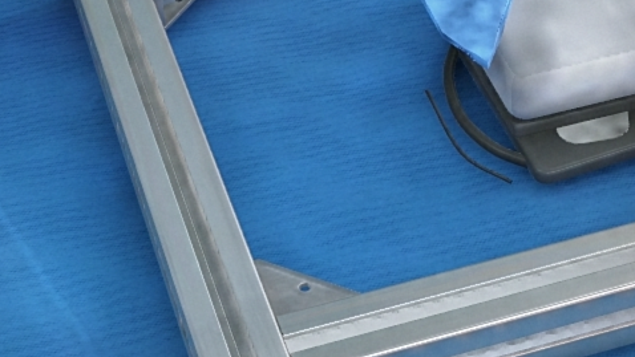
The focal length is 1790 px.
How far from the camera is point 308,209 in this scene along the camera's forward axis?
70.0 centimetres

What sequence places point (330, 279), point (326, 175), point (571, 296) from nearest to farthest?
point (571, 296) < point (330, 279) < point (326, 175)

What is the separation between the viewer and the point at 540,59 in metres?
0.692

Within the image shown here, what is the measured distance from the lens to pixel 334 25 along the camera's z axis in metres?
0.788

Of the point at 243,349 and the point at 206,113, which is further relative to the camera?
the point at 206,113

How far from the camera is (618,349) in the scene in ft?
2.075

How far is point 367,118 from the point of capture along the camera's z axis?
738mm

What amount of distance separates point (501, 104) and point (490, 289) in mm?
115

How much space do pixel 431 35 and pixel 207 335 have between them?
22.0cm

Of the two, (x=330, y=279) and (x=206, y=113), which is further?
(x=206, y=113)

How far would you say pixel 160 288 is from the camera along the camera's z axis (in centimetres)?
67.3

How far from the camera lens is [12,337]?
66.0 cm

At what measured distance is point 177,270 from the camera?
25.04 inches

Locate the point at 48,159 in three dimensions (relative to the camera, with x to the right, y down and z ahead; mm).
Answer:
(-110, -8, 734)

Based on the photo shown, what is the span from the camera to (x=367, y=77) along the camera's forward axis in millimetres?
759

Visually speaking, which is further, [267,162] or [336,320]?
[267,162]

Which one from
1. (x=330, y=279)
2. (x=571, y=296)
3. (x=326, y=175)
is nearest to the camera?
(x=571, y=296)

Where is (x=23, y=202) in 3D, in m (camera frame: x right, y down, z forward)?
(-0.117, 0.010, 0.716)

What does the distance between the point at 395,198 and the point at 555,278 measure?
93mm

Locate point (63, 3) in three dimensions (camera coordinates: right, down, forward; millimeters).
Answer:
(-116, -80, 817)

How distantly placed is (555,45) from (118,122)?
17.4 cm

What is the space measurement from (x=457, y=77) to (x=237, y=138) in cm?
9.7

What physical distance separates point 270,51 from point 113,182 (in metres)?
0.101
